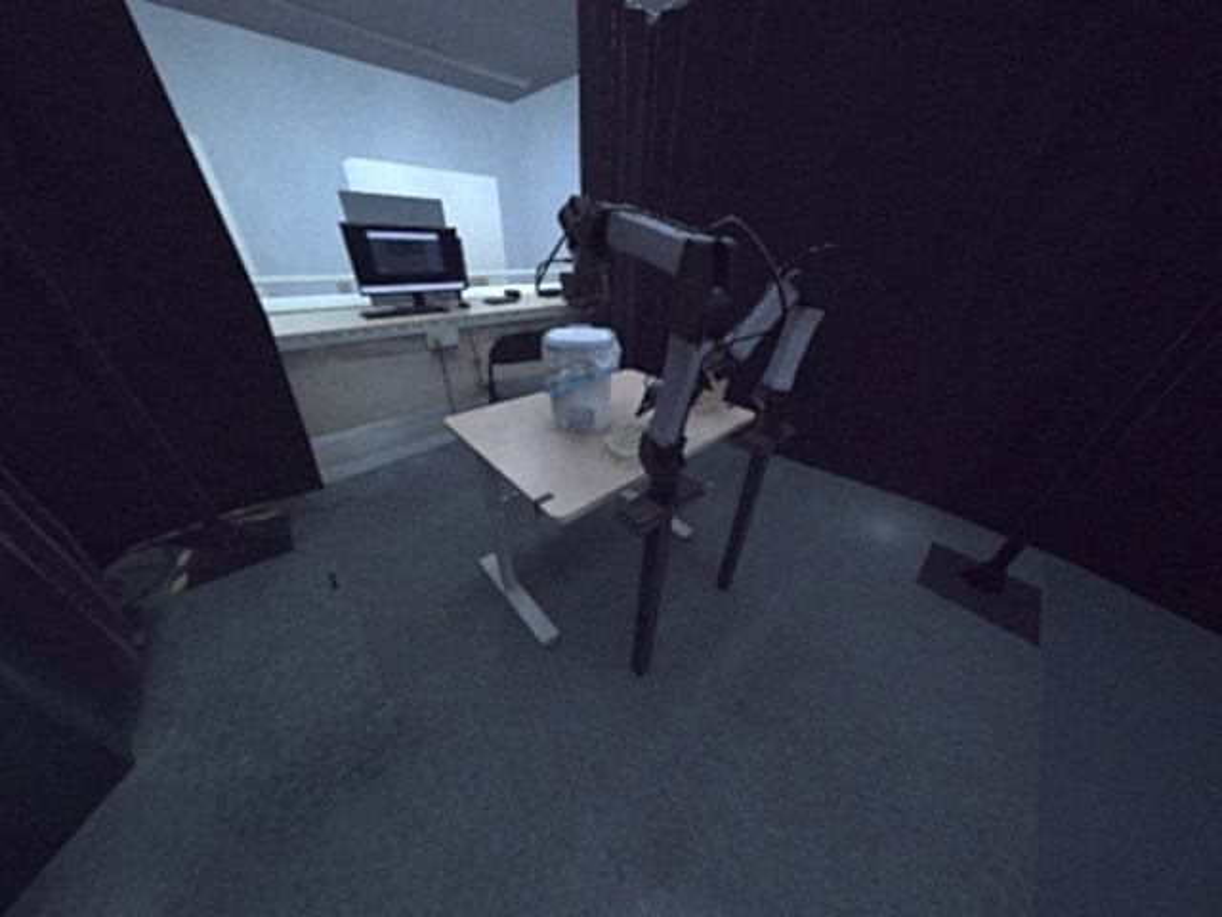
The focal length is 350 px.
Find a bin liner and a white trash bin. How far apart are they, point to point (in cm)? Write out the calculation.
Bin liner: at (579, 363), depth ~ 89.5 cm
White trash bin: at (579, 407), depth ~ 96.9 cm
Offset in the image plane ~ 10.1 cm
Depth offset = 96.9 - 89.5 = 7.4 cm
Distance = sqrt(offset in the image plane**2 + depth offset**2) = sqrt(10.1**2 + 7.4**2) = 12.5 cm
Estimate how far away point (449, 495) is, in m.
1.769
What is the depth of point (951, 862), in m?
0.765
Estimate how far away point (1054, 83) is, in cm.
115.2
